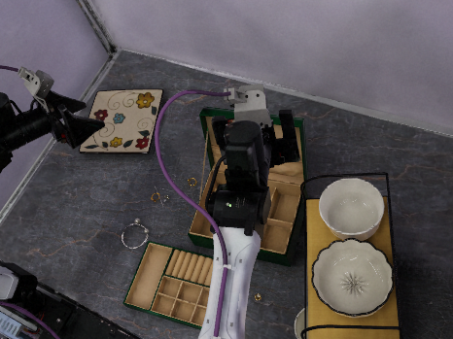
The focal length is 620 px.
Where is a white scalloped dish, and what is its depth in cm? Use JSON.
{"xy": [358, 284], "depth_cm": 111.5}
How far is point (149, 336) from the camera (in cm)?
135.0
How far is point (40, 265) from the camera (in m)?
1.535
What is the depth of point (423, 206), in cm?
134.2
